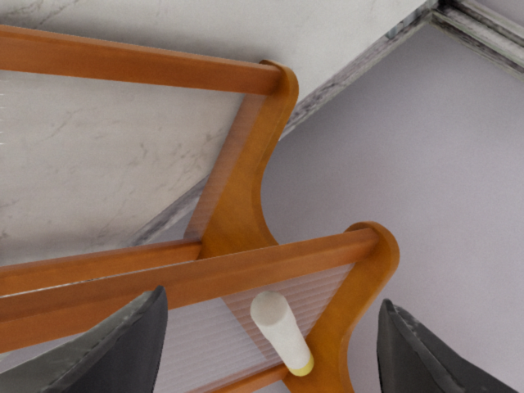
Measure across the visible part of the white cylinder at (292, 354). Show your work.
Real size ~ 1.9 cm
Endpoints: (283, 360), (307, 345)
Apparent size = sqrt((307 - 283)**2 + (360 - 345)**2) = 28 px
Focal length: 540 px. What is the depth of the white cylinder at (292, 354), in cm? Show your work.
Depth = focal length * real size / apparent size = 540 * 1.9 / 28 = 36.6 cm
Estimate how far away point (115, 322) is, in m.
0.118
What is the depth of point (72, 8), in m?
0.298
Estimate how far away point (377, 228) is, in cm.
34.6
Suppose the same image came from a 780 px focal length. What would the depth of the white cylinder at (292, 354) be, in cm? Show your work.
Depth = focal length * real size / apparent size = 780 * 1.9 / 28 = 52.9 cm
